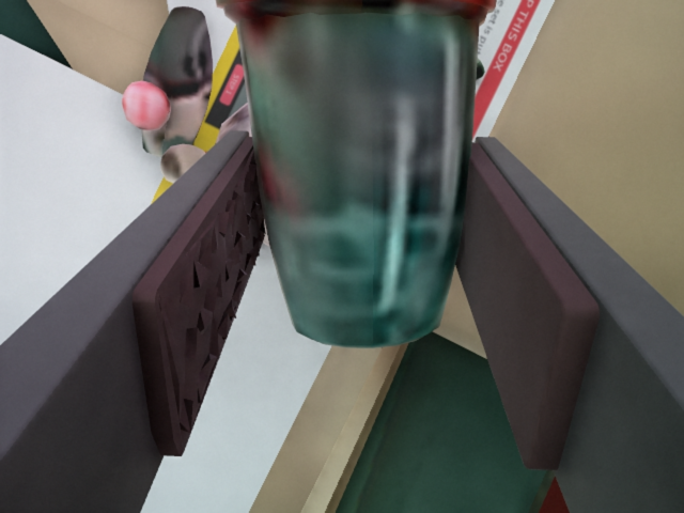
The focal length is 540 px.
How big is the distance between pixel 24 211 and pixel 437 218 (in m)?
0.172

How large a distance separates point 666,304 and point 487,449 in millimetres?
192

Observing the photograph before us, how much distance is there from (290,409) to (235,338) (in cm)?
3.3

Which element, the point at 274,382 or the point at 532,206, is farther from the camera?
the point at 274,382

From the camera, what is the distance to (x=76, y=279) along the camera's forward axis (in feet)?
0.152

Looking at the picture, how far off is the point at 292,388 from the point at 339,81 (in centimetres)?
14.6

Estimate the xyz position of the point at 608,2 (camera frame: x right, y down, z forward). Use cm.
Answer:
(9.7, -9.3, 19.7)

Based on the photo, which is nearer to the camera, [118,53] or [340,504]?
[118,53]

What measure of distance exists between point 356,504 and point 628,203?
0.518ft

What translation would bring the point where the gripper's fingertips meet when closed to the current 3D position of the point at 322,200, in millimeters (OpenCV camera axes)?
(-6, 4, -18)

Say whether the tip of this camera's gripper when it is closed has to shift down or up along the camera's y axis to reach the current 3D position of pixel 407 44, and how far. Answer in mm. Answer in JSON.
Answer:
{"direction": "up", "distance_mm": 17}

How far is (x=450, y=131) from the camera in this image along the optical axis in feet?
0.261

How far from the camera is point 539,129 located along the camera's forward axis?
199 mm

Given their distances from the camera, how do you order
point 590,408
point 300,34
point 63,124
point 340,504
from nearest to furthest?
point 590,408 < point 300,34 < point 63,124 < point 340,504

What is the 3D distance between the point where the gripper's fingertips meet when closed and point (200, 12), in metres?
0.131

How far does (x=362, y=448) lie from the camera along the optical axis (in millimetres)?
210

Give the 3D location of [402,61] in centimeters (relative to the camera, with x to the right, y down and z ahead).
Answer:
(0.8, -2.7, 7.5)

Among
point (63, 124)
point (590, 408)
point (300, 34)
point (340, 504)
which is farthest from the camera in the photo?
point (340, 504)

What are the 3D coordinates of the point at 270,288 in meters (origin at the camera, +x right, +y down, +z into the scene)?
(-0.026, 0.012, 0.198)

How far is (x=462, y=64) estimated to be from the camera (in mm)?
79

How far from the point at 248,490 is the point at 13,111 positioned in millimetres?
162

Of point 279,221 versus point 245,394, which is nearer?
point 279,221

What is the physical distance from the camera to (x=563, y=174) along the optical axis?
20.0 cm

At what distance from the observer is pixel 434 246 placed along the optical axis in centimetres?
8.3

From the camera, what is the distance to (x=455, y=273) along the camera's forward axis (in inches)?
7.92

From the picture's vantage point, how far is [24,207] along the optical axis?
0.639 feet

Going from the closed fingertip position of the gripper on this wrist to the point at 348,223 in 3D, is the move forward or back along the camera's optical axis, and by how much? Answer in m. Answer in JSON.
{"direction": "back", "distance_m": 0.018}
